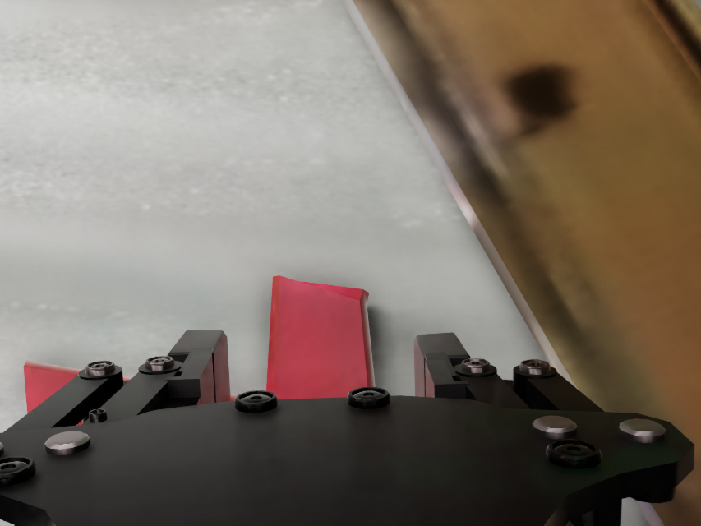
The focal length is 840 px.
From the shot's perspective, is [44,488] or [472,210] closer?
[44,488]

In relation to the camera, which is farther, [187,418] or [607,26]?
[607,26]

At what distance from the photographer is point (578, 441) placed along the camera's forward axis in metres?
0.098

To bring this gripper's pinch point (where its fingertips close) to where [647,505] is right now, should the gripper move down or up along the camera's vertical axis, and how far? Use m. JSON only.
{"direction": "down", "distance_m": 0.030}

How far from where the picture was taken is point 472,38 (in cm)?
21.9

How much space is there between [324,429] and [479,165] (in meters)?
0.115

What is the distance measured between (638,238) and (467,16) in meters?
0.073

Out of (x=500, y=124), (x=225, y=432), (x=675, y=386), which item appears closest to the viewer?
(x=225, y=432)

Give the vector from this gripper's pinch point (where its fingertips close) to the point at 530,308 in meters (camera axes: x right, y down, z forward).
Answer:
(0.047, -0.012, 0.022)

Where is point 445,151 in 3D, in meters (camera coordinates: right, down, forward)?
(0.023, -0.027, 0.208)

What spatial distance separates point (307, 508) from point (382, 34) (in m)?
0.159

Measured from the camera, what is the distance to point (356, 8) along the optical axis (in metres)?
0.223

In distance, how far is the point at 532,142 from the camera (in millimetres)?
209

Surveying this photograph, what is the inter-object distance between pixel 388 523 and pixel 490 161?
0.453ft

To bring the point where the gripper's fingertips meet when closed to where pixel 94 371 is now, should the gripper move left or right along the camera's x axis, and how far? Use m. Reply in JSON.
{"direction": "left", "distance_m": 0.036}

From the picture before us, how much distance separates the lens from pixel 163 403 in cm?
13.3

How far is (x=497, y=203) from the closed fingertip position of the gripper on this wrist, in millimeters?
63

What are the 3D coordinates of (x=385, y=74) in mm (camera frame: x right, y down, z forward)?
(9, -50, 223)

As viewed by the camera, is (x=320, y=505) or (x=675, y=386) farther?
(x=675, y=386)

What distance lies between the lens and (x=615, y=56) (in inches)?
8.59

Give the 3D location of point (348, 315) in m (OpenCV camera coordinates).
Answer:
(0.000, 0.012, 0.189)

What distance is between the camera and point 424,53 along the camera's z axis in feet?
0.714

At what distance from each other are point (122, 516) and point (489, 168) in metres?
0.143

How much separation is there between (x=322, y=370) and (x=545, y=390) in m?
0.063

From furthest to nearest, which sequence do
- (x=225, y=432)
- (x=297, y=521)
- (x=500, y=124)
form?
(x=500, y=124) → (x=225, y=432) → (x=297, y=521)

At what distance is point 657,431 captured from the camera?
3.95 inches

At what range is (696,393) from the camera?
0.189m
